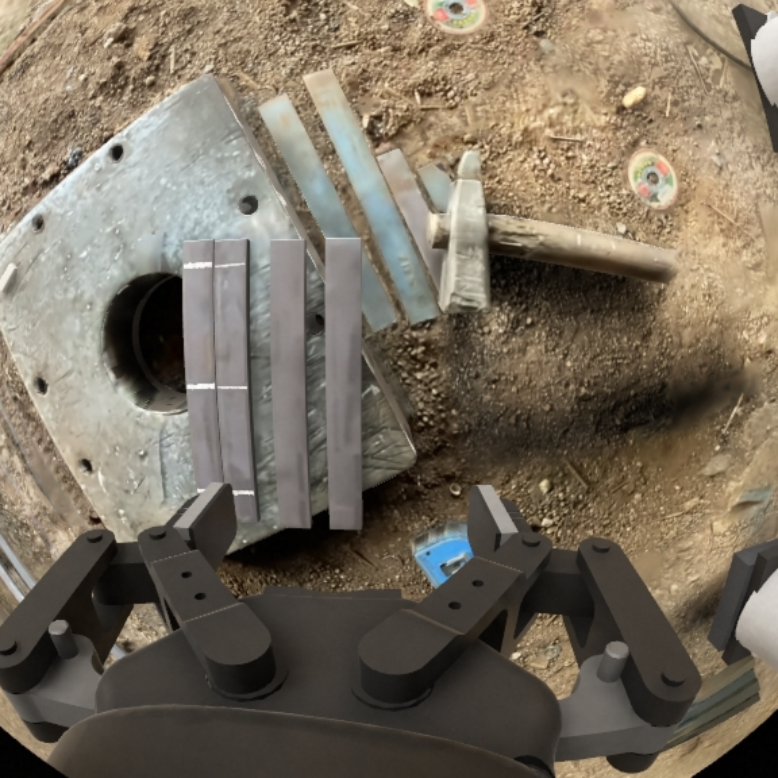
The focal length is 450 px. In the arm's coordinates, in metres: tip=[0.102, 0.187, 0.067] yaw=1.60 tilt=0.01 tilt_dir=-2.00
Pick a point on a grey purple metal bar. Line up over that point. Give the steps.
Grey purple metal bar: at (285, 350)
Going straight down, the gripper lands at: (365, 403)
Error right in the image: about -0.055 m
Error up in the image: about 0.040 m
Image right, in the arm's axes = (cos(yaw), sin(yaw)) = (cos(1.60), sin(1.60)) = (-0.029, 1.000)
Image up, in the arm's axes = (-sin(yaw), cos(yaw)) = (-1.000, -0.029)
Move = error right * image right + error up * image up = -0.055 * (-0.029, 1.000) + 0.040 * (-1.000, -0.029) = (-0.038, -0.056) m
Target = tip + move = (0.102, 0.187) + (-0.038, -0.056) = (0.064, 0.131) m
Length of the move = sqrt((-0.038)^2 + (-0.056)^2) = 0.068 m
Lined up to begin with (within 0.02 m)? 0.068 >= 0.02, so no
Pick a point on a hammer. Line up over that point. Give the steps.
Hammer: at (470, 239)
Going straight down, the gripper lands at: (365, 403)
Error right in the image: about 0.081 m
Error up in the image: about 0.121 m
Image right, in the arm's axes = (cos(yaw), sin(yaw)) = (cos(1.60), sin(1.60)) = (-0.029, 1.000)
Image up, in the arm's axes = (-sin(yaw), cos(yaw)) = (-1.000, -0.029)
Move = error right * image right + error up * image up = 0.081 * (-0.029, 1.000) + 0.121 * (-1.000, -0.029) = (-0.123, 0.077) m
Target = tip + move = (0.102, 0.187) + (-0.123, 0.077) = (-0.021, 0.264) m
Length of the move = sqrt((-0.123)^2 + 0.077^2) = 0.145 m
Lined up to begin with (within 0.02 m)? 0.145 >= 0.02, so no
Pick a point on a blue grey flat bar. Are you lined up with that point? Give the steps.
Blue grey flat bar: at (357, 161)
Going straight down, the gripper lands at: (365, 403)
Error right in the image: about -0.008 m
Error up in the image: about 0.193 m
Image right, in the arm's axes = (cos(yaw), sin(yaw)) = (cos(1.60), sin(1.60)) = (-0.029, 1.000)
Image up, in the arm's axes = (-sin(yaw), cos(yaw)) = (-1.000, -0.029)
Move = error right * image right + error up * image up = -0.008 * (-0.029, 1.000) + 0.193 * (-1.000, -0.029) = (-0.193, -0.014) m
Target = tip + move = (0.102, 0.187) + (-0.193, -0.014) = (-0.091, 0.173) m
Length of the move = sqrt((-0.193)^2 + (-0.014)^2) = 0.194 m
Lined up (within 0.02 m)? 0.194 >= 0.02, so no
